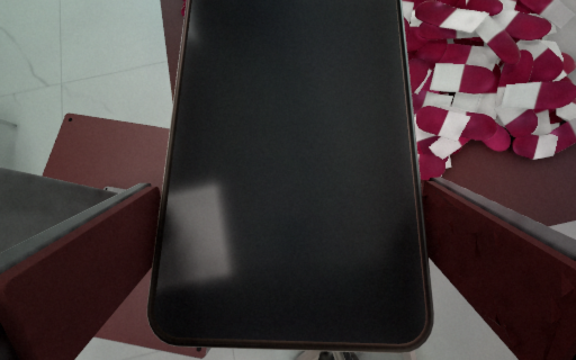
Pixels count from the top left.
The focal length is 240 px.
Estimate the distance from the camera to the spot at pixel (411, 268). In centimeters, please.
I'd say 6.8 centimetres.
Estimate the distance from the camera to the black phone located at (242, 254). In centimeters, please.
I'd say 7.0 centimetres.
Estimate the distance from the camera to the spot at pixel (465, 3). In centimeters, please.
I'd say 22.0 centimetres.
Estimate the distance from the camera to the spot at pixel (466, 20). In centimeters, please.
I'd say 20.3 centimetres.
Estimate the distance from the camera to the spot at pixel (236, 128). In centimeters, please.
I'd say 7.8 centimetres.
